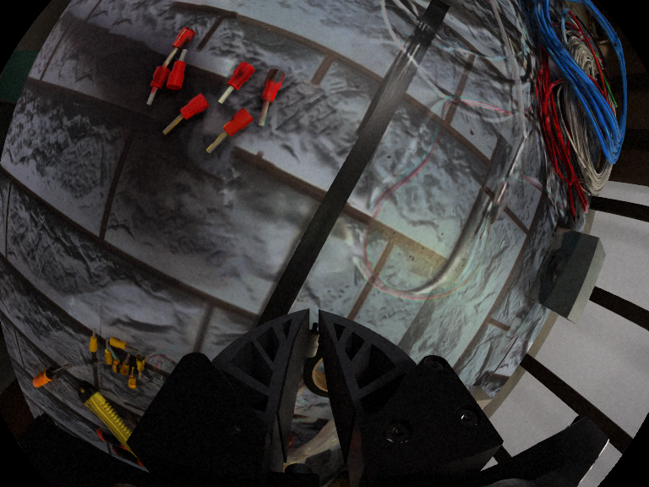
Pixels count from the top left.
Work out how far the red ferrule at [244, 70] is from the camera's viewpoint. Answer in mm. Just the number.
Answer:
118
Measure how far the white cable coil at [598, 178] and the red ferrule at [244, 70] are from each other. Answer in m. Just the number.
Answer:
0.428
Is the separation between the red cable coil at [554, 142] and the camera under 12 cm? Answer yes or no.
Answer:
no
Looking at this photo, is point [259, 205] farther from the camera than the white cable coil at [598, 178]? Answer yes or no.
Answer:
no
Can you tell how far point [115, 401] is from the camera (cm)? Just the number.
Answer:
16.2
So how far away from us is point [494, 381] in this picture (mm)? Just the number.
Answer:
242
